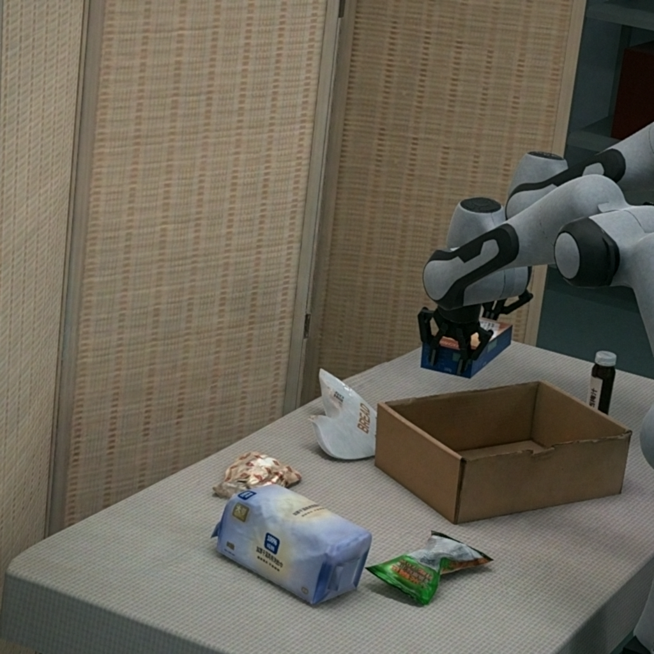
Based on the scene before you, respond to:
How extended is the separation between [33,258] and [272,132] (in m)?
0.653

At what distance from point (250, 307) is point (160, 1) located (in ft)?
2.077

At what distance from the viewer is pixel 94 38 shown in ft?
11.041

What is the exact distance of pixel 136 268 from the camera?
3577 mm

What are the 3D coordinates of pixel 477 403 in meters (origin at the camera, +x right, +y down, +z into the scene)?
(0.262, 0.134, 3.554)

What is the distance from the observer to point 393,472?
342.7 cm

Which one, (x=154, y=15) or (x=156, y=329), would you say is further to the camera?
(x=156, y=329)

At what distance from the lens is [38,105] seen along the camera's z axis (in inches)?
121.32

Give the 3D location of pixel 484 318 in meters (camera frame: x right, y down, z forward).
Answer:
(0.290, -0.016, 3.757)

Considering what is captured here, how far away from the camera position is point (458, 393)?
352.4cm

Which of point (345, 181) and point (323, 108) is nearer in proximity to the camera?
point (323, 108)

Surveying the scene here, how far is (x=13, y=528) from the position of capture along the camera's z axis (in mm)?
3281

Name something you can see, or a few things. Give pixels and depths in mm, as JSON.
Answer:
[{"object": "cardboard box", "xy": [467, 447], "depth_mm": 3571}, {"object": "dark bottle", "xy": [597, 385], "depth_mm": 3645}, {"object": "bread package", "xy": [334, 436], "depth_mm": 3491}, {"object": "snack bag", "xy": [445, 554], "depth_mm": 3089}, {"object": "light purple tissue pack", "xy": [265, 533], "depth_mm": 3031}]

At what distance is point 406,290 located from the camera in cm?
433.4

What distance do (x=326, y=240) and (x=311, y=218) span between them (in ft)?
1.564

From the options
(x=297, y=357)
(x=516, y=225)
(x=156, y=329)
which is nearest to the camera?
(x=516, y=225)

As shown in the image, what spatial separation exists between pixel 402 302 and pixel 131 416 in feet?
2.843

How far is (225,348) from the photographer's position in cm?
376.5
